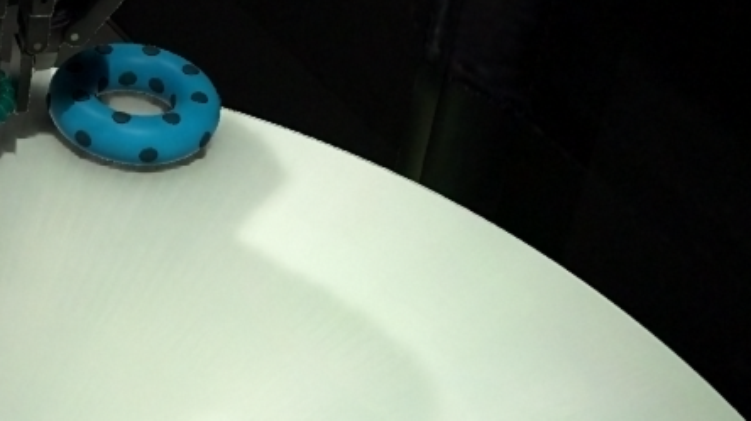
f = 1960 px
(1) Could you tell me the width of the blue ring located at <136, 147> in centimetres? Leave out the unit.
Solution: 9.5
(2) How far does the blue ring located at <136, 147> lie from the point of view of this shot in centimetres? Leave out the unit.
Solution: 105.6
